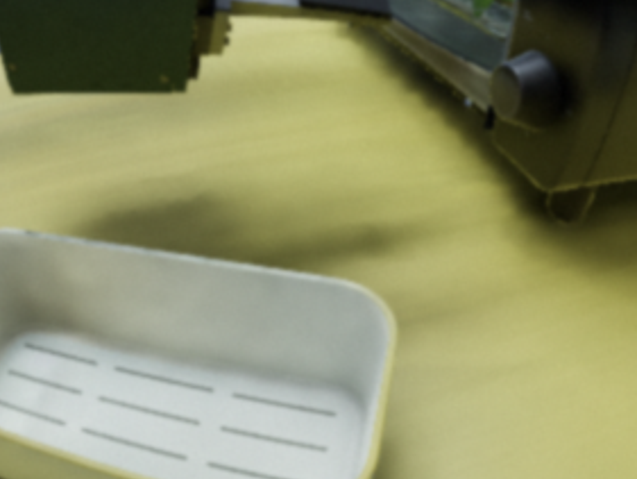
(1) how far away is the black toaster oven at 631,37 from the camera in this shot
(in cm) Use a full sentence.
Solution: From the lens, the black toaster oven at 631,37 is about 18.8 cm away.
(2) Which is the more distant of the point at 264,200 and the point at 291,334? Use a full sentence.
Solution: Between the point at 264,200 and the point at 291,334, the more distant from the lens is the point at 264,200.
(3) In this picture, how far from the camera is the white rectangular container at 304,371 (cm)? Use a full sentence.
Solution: The distance from the camera to the white rectangular container at 304,371 comes out to 18.5 cm.
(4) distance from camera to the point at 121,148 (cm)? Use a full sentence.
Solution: In camera coordinates, the point at 121,148 has a depth of 32.4 cm.
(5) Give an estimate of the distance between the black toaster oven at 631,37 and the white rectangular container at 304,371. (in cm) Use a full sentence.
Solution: Measured point to point, the black toaster oven at 631,37 and the white rectangular container at 304,371 are 18.1 cm apart.
